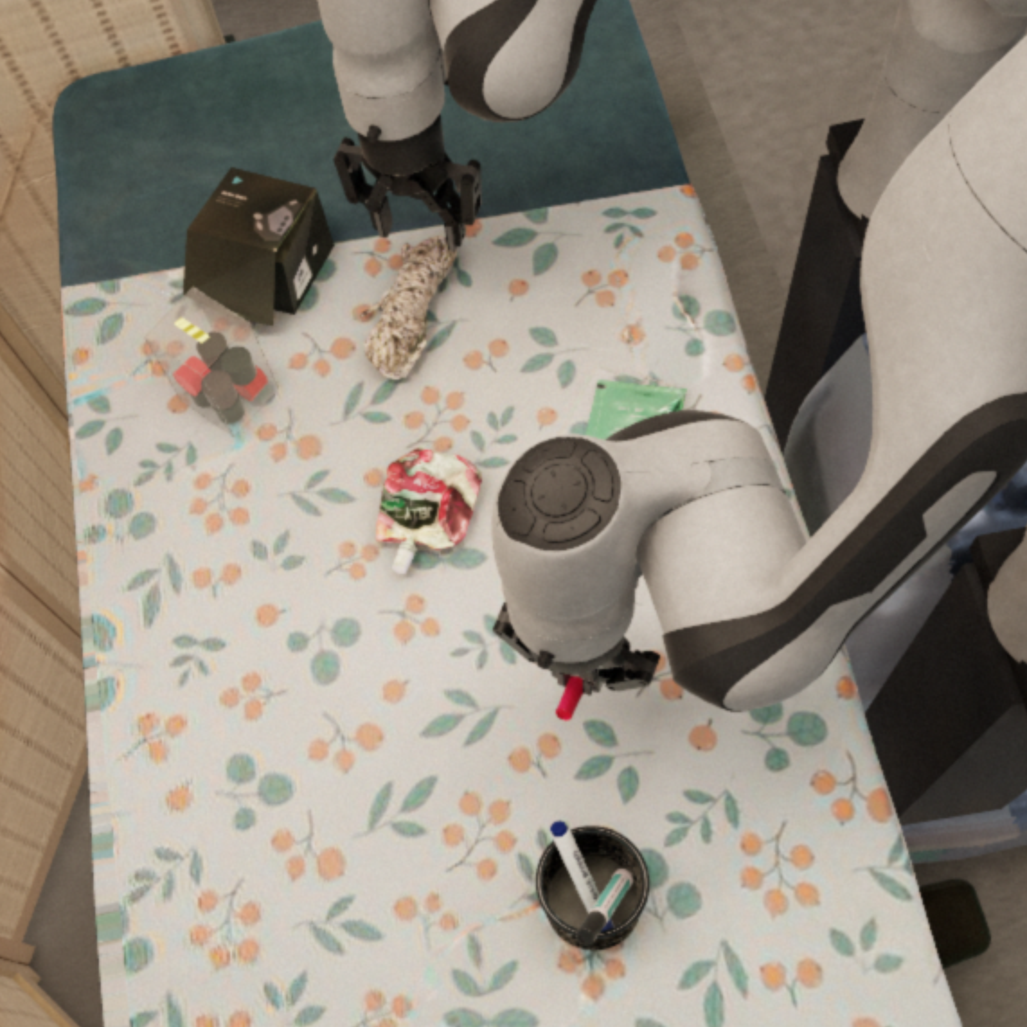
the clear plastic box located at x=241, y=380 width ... 13.6 centimeters
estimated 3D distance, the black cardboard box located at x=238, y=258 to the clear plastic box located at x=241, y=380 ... 13.4 centimeters
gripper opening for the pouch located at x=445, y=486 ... 9.1 centimeters
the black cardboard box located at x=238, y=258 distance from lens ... 121.2 centimeters
